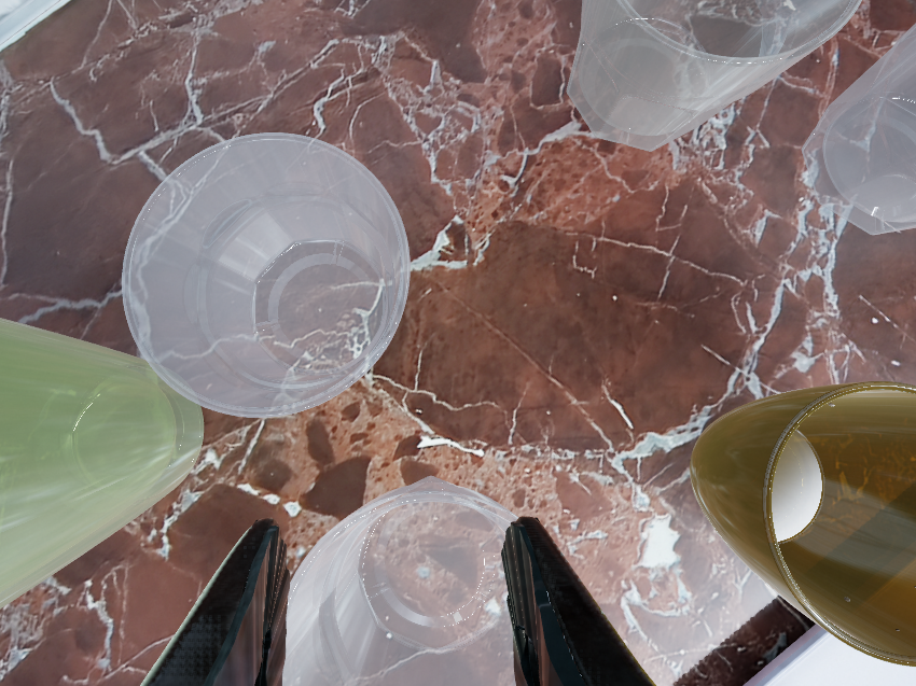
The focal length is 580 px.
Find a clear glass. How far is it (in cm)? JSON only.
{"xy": [318, 277], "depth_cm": 25.0}
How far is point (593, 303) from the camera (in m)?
0.252
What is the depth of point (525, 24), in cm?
27.9
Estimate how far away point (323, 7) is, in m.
0.284
